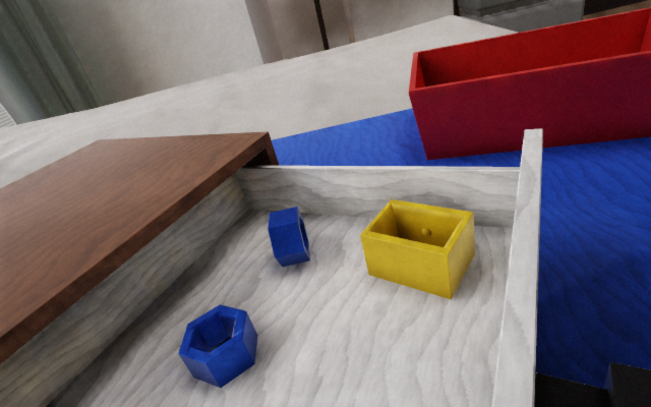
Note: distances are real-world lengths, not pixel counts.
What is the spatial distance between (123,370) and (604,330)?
0.154 metres

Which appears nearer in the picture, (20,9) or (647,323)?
(647,323)

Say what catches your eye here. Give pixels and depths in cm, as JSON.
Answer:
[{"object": "ring", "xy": [198, 330], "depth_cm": 12.1}, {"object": "yellow hollow box", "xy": [438, 259], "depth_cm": 11.5}]

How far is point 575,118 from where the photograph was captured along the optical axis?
0.200 meters

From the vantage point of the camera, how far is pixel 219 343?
0.128m

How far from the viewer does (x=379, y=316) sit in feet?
0.401

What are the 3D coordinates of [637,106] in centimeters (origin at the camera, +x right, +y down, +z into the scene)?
(15.6, -4.9, 19.0)

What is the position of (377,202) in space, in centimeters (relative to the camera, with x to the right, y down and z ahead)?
(2.3, 0.0, 16.5)

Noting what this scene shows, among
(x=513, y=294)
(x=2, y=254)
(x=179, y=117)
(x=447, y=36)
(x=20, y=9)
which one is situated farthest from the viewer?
(x=20, y=9)

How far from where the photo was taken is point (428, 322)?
116 mm

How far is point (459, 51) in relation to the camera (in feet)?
0.899

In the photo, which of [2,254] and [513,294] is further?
[2,254]

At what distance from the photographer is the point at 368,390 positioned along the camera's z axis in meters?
0.102

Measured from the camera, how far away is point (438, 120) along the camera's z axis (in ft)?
0.703

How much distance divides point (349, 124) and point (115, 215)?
21.5cm

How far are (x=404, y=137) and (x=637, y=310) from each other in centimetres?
17.6

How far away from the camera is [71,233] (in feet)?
0.447

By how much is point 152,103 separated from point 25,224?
2.364 ft
